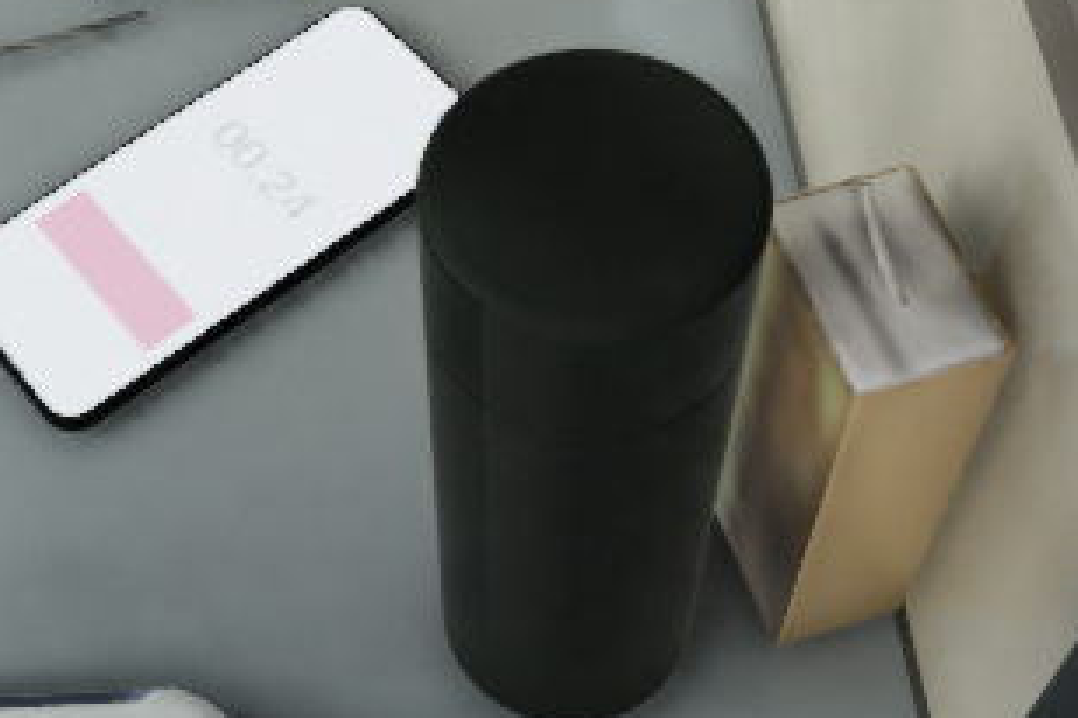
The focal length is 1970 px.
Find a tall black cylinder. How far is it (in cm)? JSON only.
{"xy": [607, 236], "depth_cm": 35.8}
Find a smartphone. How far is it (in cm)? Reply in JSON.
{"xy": [267, 187], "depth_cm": 60.0}
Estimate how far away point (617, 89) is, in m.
0.38
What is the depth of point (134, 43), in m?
0.65
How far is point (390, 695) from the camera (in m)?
0.52
